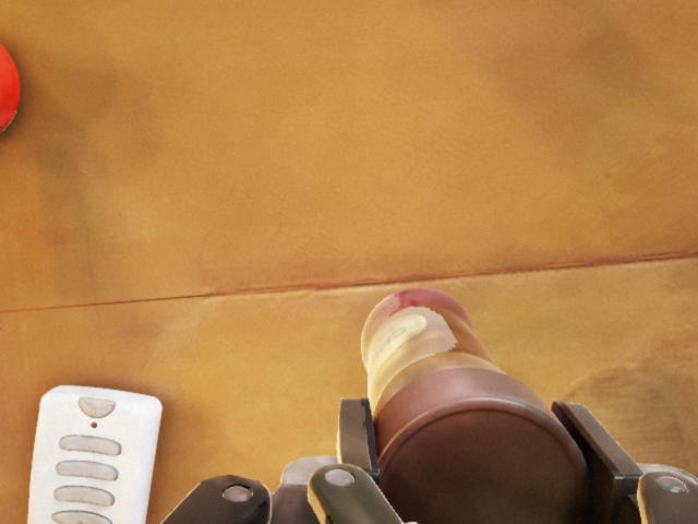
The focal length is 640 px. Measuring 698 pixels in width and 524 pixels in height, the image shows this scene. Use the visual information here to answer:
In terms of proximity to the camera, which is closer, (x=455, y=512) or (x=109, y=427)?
(x=455, y=512)

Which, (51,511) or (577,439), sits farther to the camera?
(51,511)

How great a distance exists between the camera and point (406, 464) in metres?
0.14

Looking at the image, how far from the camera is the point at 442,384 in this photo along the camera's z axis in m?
0.14

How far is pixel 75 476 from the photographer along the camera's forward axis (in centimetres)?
27.2

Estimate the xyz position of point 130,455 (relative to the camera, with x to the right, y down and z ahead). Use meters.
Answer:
(-0.093, 0.082, 0.273)

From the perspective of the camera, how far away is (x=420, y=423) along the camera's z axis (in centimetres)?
13.4

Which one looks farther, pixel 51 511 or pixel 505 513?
pixel 51 511

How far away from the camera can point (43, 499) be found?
0.893 ft

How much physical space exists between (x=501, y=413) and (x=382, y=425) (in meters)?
0.03

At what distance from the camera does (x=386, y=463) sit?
13.6 centimetres

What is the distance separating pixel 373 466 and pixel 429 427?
15mm

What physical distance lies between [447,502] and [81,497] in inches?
7.72

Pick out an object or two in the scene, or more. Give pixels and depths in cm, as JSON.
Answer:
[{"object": "white remote", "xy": [75, 453], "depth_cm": 27.3}]

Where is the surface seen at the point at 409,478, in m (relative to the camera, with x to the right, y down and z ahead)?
(0.013, 0.046, 0.137)

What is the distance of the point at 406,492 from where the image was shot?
0.450ft

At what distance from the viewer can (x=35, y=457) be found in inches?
10.72

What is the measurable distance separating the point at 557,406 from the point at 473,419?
0.04 m
